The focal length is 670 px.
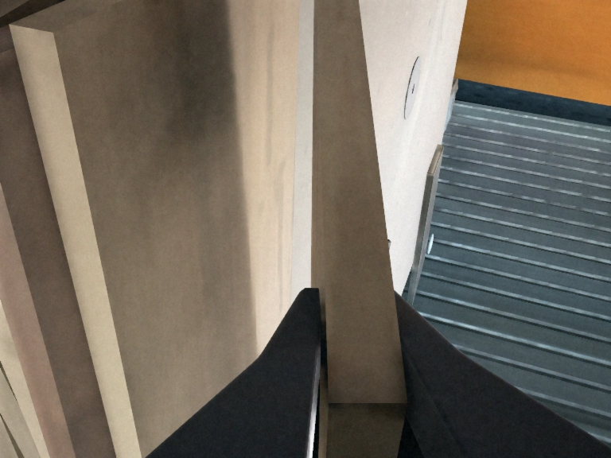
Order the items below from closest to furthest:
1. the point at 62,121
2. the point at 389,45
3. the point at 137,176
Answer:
1. the point at 62,121
2. the point at 137,176
3. the point at 389,45

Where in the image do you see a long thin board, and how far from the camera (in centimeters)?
(436, 171), 158.4 centimeters

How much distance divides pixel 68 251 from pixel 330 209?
8.4 centimetres

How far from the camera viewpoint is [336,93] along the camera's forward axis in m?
0.135

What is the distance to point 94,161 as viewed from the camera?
0.151 metres

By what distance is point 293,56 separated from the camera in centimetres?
26.5

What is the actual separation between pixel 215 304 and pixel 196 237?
4.0 cm

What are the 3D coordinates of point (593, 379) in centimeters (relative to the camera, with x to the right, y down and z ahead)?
(75.6, 39.6, 176.2)

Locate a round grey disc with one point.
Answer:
(408, 102)

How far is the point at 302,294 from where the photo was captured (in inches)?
4.54

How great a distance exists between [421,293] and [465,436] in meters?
1.976

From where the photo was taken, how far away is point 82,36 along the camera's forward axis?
0.137 meters

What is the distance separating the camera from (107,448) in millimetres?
214

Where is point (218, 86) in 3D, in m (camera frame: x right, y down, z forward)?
(-0.027, -0.044, 0.205)

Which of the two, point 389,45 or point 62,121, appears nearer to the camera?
point 62,121

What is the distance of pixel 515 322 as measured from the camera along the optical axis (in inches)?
75.35

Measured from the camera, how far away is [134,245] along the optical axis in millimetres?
179

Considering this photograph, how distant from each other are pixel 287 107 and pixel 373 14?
42.2cm

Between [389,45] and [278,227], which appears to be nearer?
[278,227]
